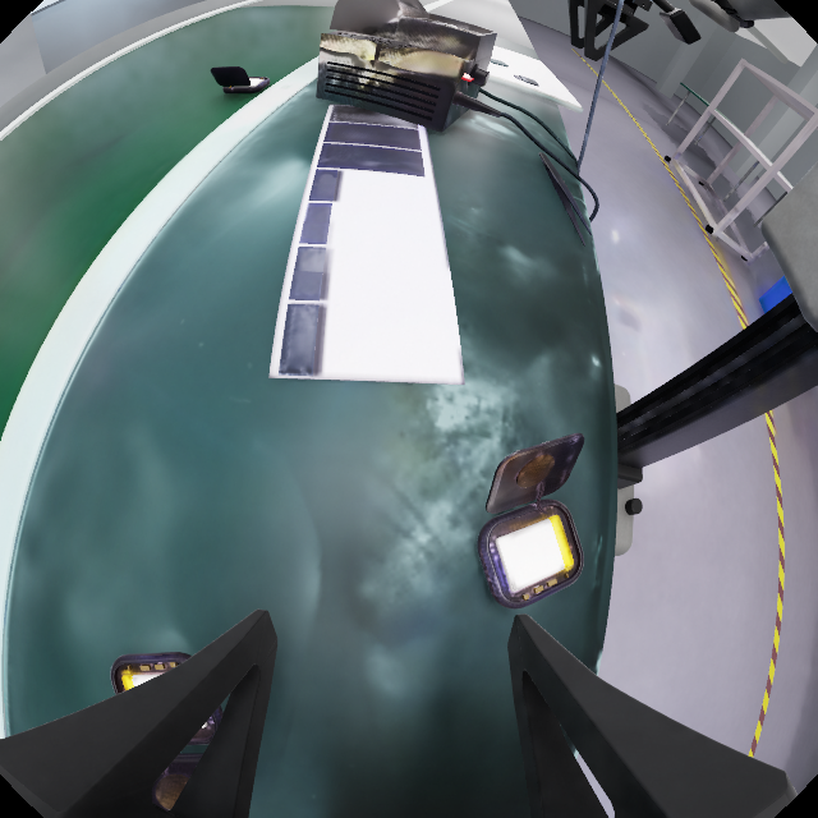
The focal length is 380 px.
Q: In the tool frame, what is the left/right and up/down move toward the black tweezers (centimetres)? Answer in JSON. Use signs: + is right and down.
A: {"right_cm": 13.7, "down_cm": -19.5}
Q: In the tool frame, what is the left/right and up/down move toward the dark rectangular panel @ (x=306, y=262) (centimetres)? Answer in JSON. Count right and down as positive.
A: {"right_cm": -5.2, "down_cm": -10.1}
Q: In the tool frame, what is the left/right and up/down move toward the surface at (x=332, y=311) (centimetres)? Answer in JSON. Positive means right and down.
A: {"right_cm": -3.4, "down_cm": -7.4}
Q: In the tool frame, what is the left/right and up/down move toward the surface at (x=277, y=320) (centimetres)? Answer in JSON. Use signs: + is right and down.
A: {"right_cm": -6.0, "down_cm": -7.1}
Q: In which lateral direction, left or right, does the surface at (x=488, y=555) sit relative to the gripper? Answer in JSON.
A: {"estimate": "right"}
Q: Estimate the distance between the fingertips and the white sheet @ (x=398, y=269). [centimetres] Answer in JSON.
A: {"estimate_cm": 18.1}
